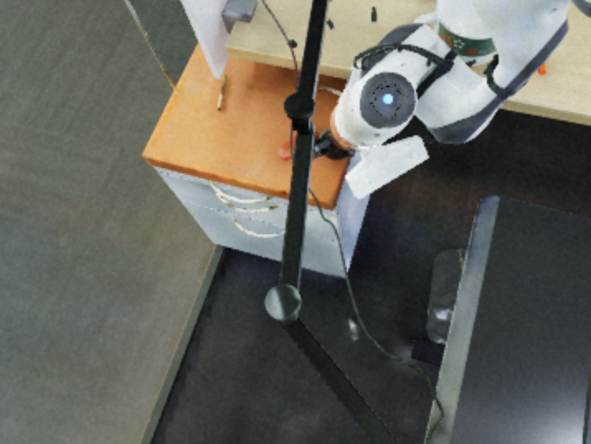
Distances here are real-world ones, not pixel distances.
Between the spot at pixel (184, 32) and the spot at pixel (330, 155), what's the distance?

The distance is about 3.8 feet.

Find which of the spot at pixel (302, 329) and the spot at pixel (284, 443) lies farther from the camera.

The spot at pixel (284, 443) lies farther out.

Which is the more distant of the spot at pixel (330, 155) and the spot at pixel (421, 208)?

The spot at pixel (421, 208) is more distant.

